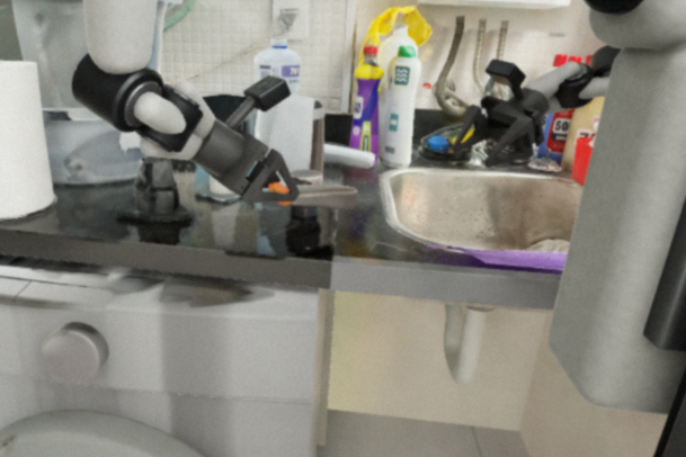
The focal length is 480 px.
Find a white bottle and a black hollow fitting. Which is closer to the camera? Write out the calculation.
White bottle: at (402, 114), depth: about 103.8 cm
Black hollow fitting: at (152, 197), depth: about 68.1 cm
Compare the depths: 68.1 < 103.8
Answer: black hollow fitting
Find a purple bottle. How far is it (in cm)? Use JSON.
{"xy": [368, 139], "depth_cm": 106.0}
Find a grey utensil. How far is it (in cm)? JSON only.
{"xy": [338, 198], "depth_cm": 65.2}
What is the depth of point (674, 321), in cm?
32.9
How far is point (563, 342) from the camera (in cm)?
41.6
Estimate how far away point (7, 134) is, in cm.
64.1
